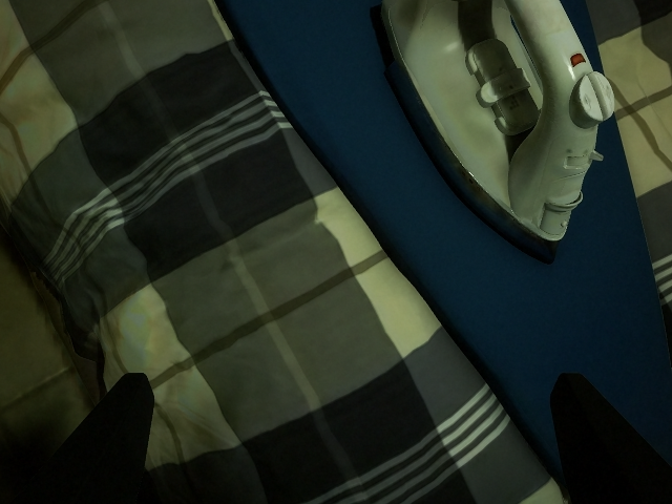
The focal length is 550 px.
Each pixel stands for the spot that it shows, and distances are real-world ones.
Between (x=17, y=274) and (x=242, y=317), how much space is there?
0.791m

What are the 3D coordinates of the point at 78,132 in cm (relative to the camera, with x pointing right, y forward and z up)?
(-22.0, 46.7, 10.2)

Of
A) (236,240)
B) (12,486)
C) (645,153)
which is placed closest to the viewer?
(236,240)

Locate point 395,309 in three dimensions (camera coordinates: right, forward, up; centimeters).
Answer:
(4.8, 43.9, -4.6)

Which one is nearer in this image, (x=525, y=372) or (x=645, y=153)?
(x=525, y=372)

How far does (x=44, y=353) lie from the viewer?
1.010 metres

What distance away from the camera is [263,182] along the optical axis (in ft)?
1.430

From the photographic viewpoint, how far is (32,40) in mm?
464

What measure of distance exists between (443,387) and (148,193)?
28.7 centimetres

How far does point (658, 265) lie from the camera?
0.510 meters

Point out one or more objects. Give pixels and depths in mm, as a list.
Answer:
- iron (481, 97): 414 mm

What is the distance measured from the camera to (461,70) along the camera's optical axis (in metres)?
0.421

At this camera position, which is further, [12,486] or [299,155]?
[12,486]

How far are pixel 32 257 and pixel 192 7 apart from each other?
1.010ft

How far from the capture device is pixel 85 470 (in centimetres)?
9.2

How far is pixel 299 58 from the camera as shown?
17.25 inches

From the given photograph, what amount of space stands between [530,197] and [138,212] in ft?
1.031

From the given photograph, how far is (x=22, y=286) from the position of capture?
3.352 feet
